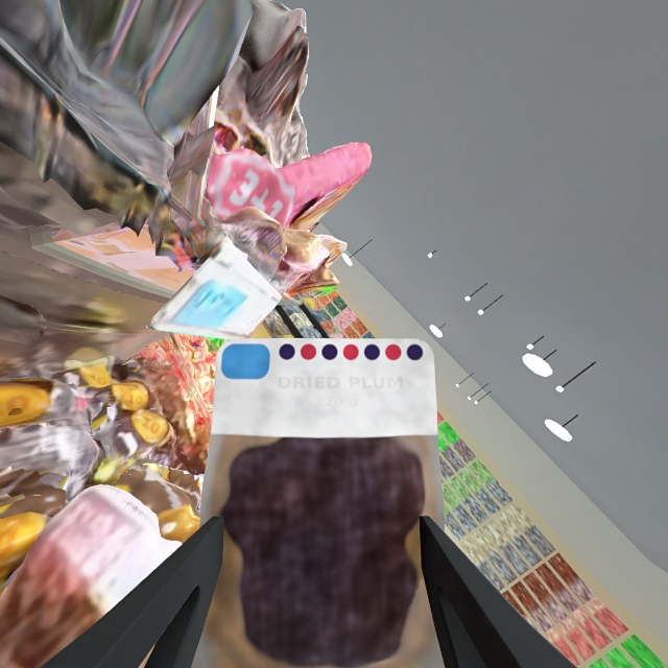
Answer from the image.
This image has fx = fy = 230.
Question: How far do I shift left or right to line up with the price tag at column 203, row 311 in inches?
Answer: The lateral offset of the price tag at column 203, row 311 from the gripper fingertips is 2.5 inches to the left.

Question: please estimate depth for the price tag at column 203, row 311
Measure in inches.
Answer: Looking through the camera, the price tag at column 203, row 311 is about 4.7 inches away.

